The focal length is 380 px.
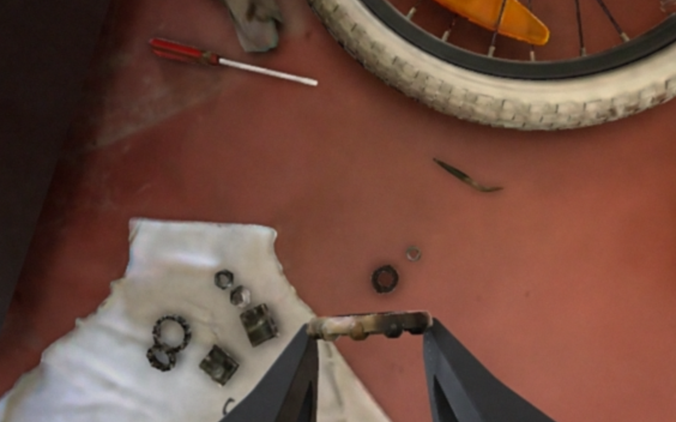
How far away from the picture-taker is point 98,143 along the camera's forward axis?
33.6 centimetres

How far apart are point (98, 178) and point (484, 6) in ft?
1.098

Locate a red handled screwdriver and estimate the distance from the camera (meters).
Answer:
(168,49), 0.312 meters

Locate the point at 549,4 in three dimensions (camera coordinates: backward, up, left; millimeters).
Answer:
(-284, 162, -166)

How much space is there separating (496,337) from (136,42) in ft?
1.261

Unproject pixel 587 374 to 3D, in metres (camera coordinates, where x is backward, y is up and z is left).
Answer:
(-0.280, -0.129, -0.198)

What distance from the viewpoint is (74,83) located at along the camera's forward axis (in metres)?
0.293

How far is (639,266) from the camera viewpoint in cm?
27.5

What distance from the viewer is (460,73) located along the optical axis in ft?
0.797

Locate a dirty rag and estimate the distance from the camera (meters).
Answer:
(255, 13), 0.295 meters

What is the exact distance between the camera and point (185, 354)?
0.324 meters

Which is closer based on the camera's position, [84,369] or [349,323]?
[349,323]

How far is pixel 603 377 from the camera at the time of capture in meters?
0.279

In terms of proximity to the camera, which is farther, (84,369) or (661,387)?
(84,369)

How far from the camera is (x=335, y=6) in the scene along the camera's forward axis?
10.00 inches

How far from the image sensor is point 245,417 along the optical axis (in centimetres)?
6.4

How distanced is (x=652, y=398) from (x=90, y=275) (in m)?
0.470

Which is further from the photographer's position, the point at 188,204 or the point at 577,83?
the point at 188,204
